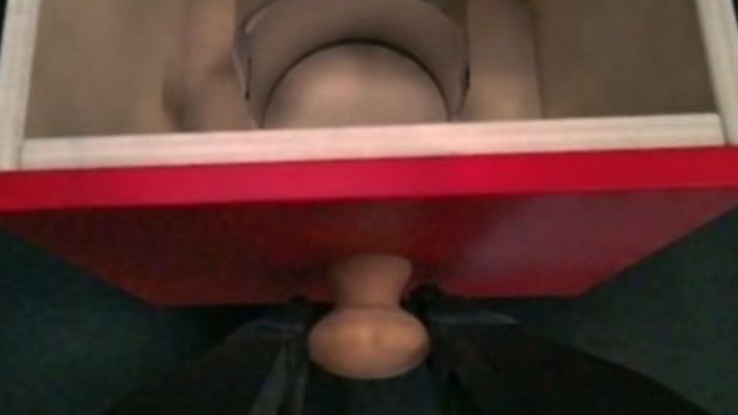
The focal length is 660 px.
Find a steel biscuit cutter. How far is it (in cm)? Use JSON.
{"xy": [347, 5], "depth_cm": 17.8}
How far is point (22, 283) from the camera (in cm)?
19.5
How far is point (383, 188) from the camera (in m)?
0.09
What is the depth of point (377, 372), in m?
0.12
